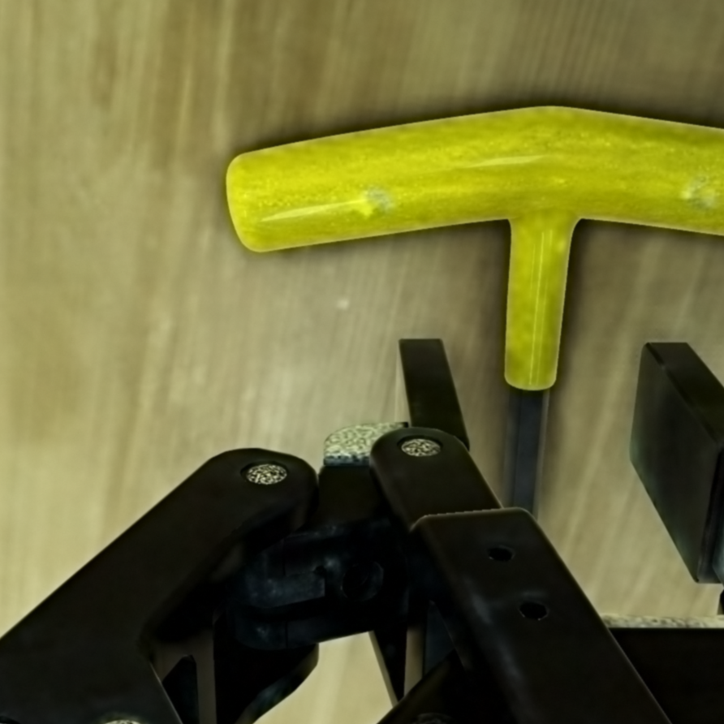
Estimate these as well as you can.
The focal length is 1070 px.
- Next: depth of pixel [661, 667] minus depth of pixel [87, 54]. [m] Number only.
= -0.081
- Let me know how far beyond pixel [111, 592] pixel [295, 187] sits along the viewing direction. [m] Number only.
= 0.070
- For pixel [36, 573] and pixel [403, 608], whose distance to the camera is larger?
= pixel [36, 573]
